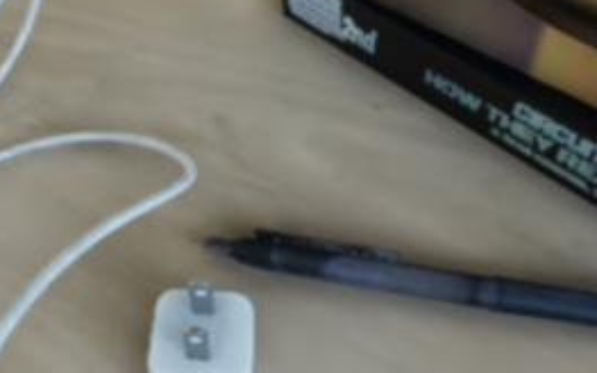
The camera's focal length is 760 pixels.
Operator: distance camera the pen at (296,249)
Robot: It's roughly 9.5 inches from the lens.
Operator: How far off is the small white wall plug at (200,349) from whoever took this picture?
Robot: Roughly 7.7 inches.
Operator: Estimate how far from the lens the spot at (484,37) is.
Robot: 10.3 inches.
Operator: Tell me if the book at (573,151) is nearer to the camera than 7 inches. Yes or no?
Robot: no
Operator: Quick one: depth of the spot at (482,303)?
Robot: I'd say 9.4 inches.
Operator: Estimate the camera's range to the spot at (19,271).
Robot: 9.6 inches.
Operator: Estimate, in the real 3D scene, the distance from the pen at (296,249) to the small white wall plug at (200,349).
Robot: Just about 2.2 inches.
